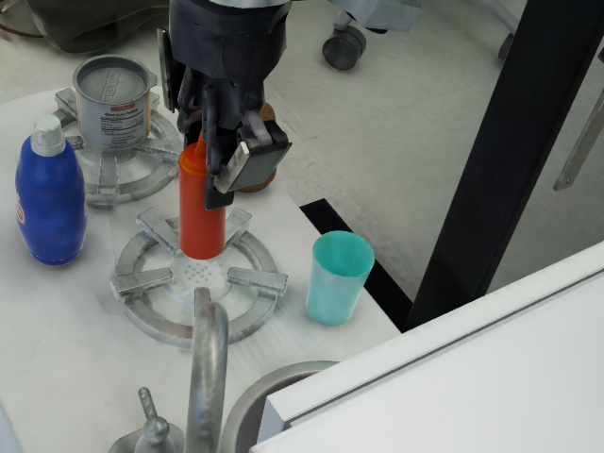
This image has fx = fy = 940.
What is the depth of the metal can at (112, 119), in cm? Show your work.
Real size ≈ 6.1 cm
Opposite edges: (78, 119), (150, 119)
Size in the image = 150 - 78 = 72 px
Distance from the camera = focal length * real size / size in the image = 940 * 6.1 / 72 = 79.6 cm
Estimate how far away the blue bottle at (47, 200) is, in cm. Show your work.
Real size ≈ 5.2 cm
Opposite edges: (16, 200), (85, 200)
Size in the image = 85 - 16 = 69 px
Distance from the camera = focal length * real size / size in the image = 940 * 5.2 / 69 = 70.8 cm
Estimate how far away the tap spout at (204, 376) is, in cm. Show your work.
Real size ≈ 1.9 cm
Opposite edges: (190, 376), (225, 378)
Size in the image = sqrt((225 - 190)^2 + (378 - 376)^2) = 35 px
Distance from the camera = focal length * real size / size in the image = 940 * 1.9 / 35 = 51.0 cm
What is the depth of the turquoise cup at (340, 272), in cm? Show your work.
Real size ≈ 7.8 cm
Opposite edges: (334, 326), (346, 231)
Size in the image = sqrt((346 - 334)^2 + (326 - 231)^2) = 96 px
Distance from the camera = focal length * real size / size in the image = 940 * 7.8 / 96 = 76.4 cm
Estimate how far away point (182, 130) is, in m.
0.658
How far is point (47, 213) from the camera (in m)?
0.711
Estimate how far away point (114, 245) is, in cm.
78.0
